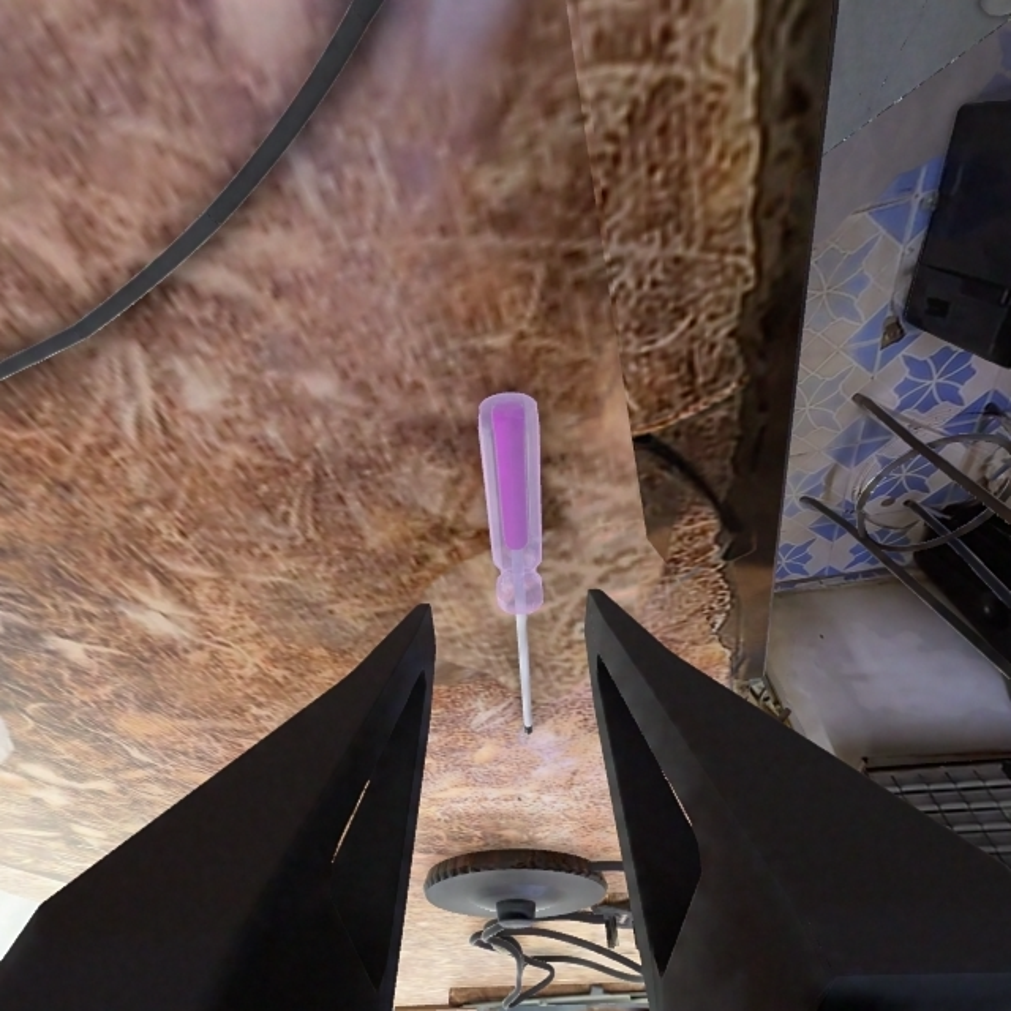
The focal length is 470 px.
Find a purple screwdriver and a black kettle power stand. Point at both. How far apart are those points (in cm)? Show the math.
Purple screwdriver: pixel (499, 438), depth ~ 12.2 cm
Black kettle power stand: pixel (515, 879), depth ~ 36.9 cm
Offset in the image plane ~ 31.0 cm
Depth offset = 36.9 - 12.2 = 24.7 cm
Total distance = sqrt(offset in the image plane**2 + depth offset**2) = sqrt(31.0**2 + 24.7**2) = 39.6 cm
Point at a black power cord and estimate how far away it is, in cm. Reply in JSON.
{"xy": [621, 912], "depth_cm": 43.8}
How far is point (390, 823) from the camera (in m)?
0.085
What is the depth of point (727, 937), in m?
0.046
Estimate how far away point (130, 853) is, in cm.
4.4
